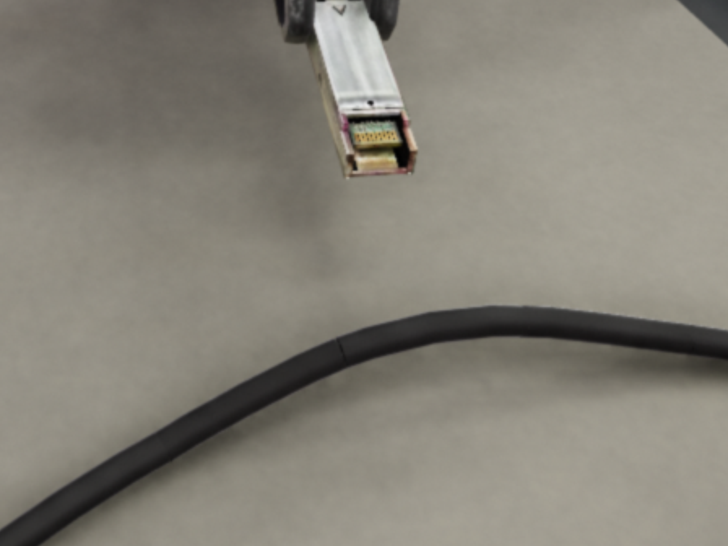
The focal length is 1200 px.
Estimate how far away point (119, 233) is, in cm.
26.1
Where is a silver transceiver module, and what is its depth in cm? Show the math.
Position in the image: (351, 67)
Edges: (318, 85), (390, 65)
Span in the image = sqrt((390 - 318)**2 + (85 - 65)**2) = 75 px
Real span ~ 1.5 cm
Depth = focal length * real span / span in the image = 1200 * 1.5 / 75 = 24.0 cm
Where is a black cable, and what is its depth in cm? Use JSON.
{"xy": [316, 364], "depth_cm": 21.8}
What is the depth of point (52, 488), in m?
0.21
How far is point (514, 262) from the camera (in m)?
0.26
